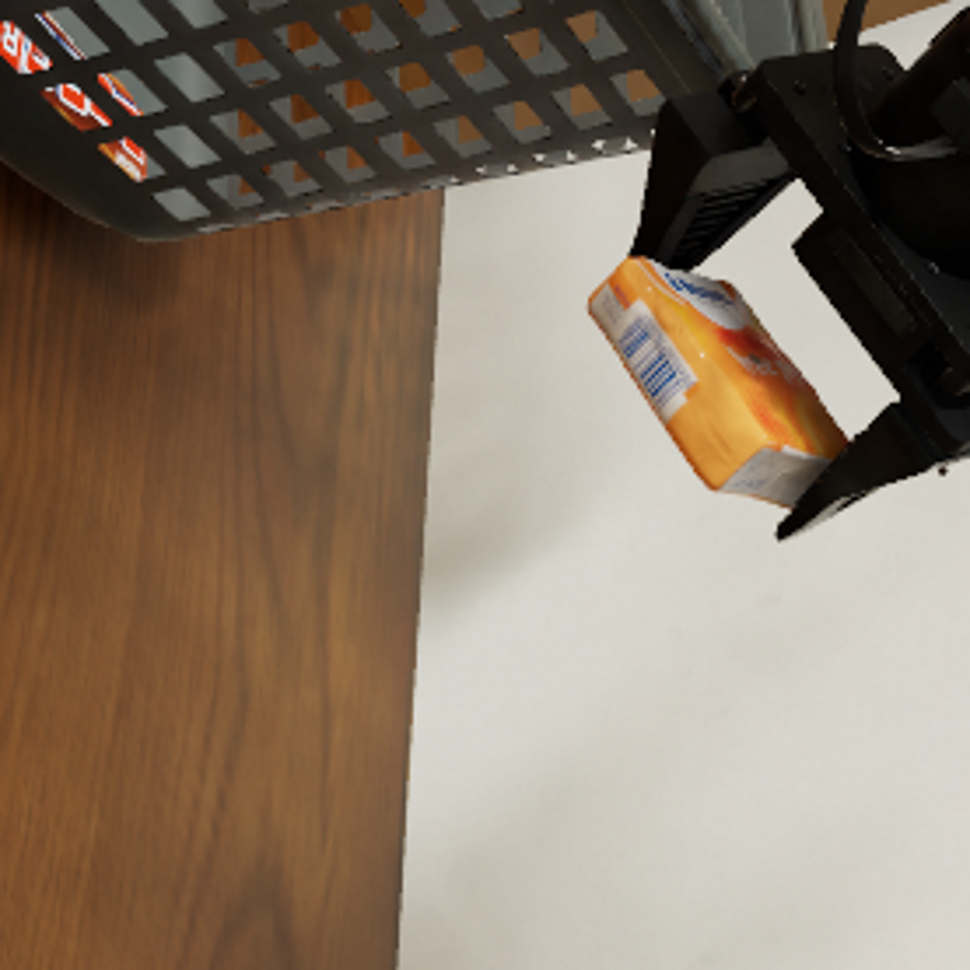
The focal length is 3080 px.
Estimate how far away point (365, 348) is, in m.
1.405
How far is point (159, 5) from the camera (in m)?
1.019
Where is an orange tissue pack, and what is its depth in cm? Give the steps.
Pixel: (758, 404)
Opposite edges: (625, 259), (801, 493)
Size in the image = √((801 − 625)² + (493 − 259)²) = 293 px
Actual size ≈ 8.0 cm
Depth = focal length × actual size ÷ size in the image = 3080 × 8.0 ÷ 293 = 84.1 cm
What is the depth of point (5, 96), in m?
1.062
